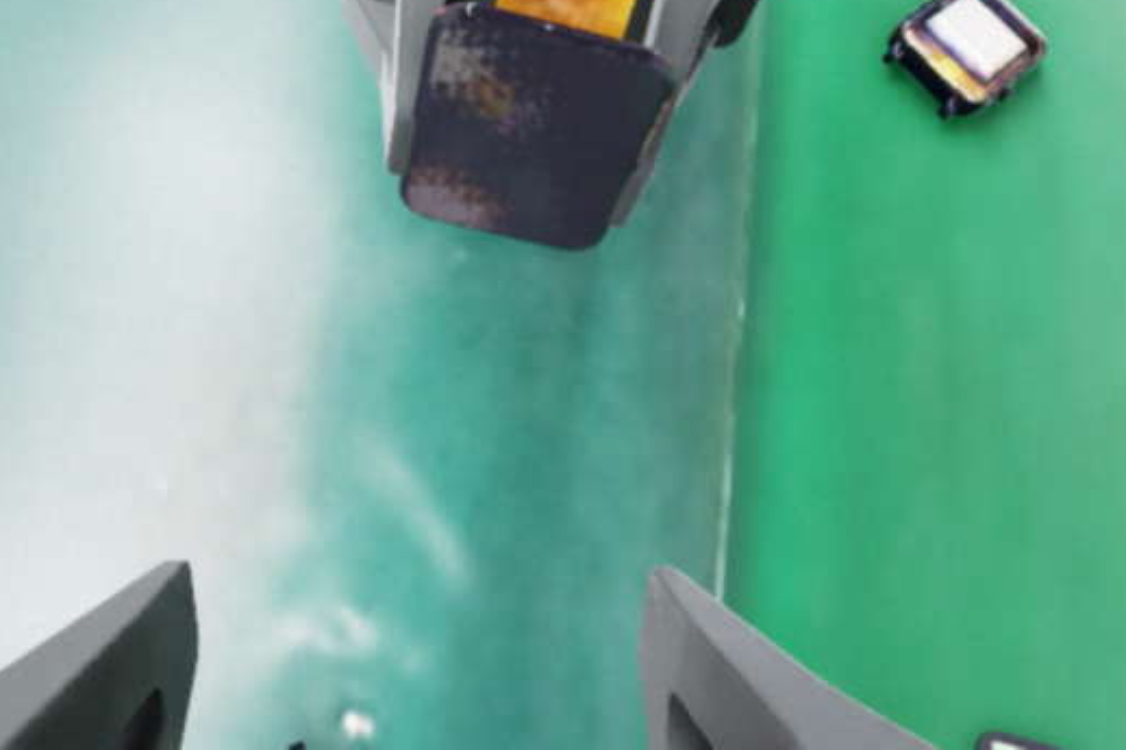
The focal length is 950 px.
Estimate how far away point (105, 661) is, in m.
0.08
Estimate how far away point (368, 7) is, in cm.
18.4
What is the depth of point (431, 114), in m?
0.14
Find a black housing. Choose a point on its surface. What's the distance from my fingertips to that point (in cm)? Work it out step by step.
Where the fingertips would meet: pixel (421, 604), depth ≈ 11.5 cm
Black housing: pixel (985, 44), depth ≈ 30.4 cm
Ahead = object depth − fingertip depth = 30.4 − 11.5 = 18.9 cm
Right of the fingertips ≈ 17.0 cm
Down from the fingertips ≈ -13.1 cm
Total distance = √(ahead² + right² + down²) = √(18.9² + 17.0² + (-13.1)²) = 28.6 cm
